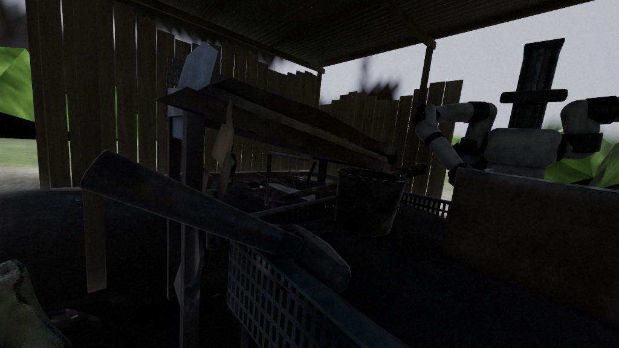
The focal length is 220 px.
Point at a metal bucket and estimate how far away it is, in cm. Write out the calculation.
Pixel: (370, 190)
Edges: (336, 198), (398, 207)
Apparent span = √((398 − 336)² + (207 − 198)²) = 63 px
Actual span ≈ 17.6 cm
Depth = focal length × actual span ÷ apparent span = 220 × 17.6 ÷ 63 = 61.5 cm
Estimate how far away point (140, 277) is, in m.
1.093
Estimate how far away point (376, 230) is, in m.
0.617
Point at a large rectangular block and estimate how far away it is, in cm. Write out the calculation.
Pixel: (543, 215)
Edges: (529, 291), (545, 180)
Apparent span = √((545 − 529)² + (291 − 180)²) = 112 px
Actual span ≈ 24.5 cm
Depth = focal length × actual span ÷ apparent span = 220 × 24.5 ÷ 112 = 48.1 cm
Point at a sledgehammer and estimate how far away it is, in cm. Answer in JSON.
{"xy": [129, 187], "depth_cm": 24.2}
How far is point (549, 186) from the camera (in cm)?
46.4
